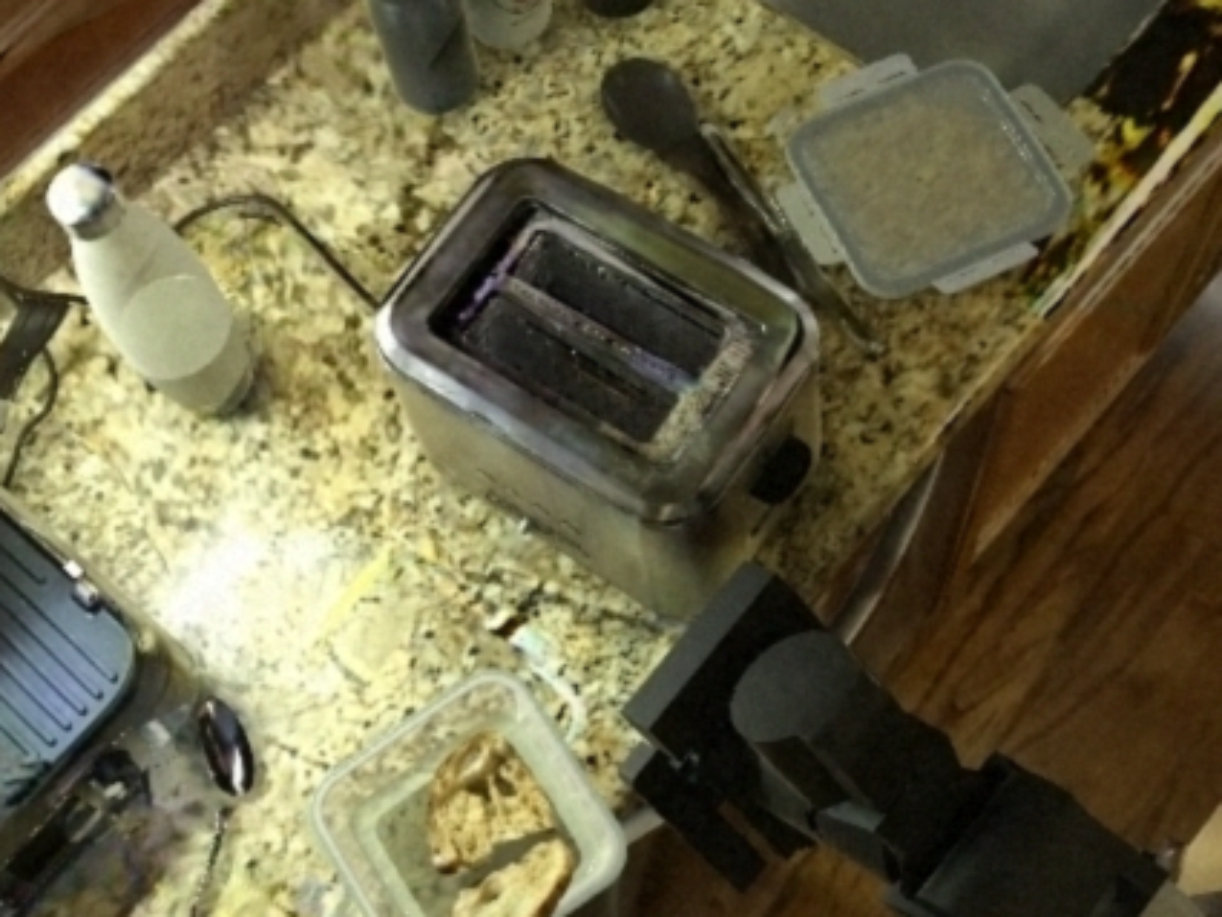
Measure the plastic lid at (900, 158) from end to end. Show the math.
True span ≈ 19.4 cm
Endpoints: (825, 112), (1036, 241)
Span in pixels = sqrt((1036 - 825)^2 + (241 - 112)^2) = 247 px
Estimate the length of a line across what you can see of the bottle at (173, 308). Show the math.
True span ≈ 8.2 cm
Endpoints: (118, 347), (215, 281)
Span in pixels = sqrt((215 - 118)^2 + (347 - 281)^2) = 117 px
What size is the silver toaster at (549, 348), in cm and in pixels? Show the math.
True span ≈ 29.0 cm
Endpoints: (408, 265), (797, 494)
Span in pixels = sqrt((797 - 408)^2 + (494 - 265)^2) = 451 px
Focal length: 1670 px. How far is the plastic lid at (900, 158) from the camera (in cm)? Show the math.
Distance = focal length * true span / span in pixels = 1670 * 19.4 / 247 = 131.2 cm
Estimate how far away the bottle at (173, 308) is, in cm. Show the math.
Distance = focal length * true span / span in pixels = 1670 * 8.2 / 117 = 117.0 cm
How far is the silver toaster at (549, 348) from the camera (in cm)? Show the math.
Distance = focal length * true span / span in pixels = 1670 * 29.0 / 451 = 107.4 cm
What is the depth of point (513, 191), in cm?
110.6
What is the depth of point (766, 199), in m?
1.299
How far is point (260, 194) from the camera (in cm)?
136.7
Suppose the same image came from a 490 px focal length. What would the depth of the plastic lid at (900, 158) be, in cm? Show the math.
Distance = focal length * true span / span in pixels = 490 * 19.4 / 247 = 38.5 cm
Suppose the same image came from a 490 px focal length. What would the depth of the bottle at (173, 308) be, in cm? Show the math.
Distance = focal length * true span / span in pixels = 490 * 8.2 / 117 = 34.3 cm
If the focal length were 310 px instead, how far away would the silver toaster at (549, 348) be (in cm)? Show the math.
Distance = focal length * true span / span in pixels = 310 * 29.0 / 451 = 19.9 cm
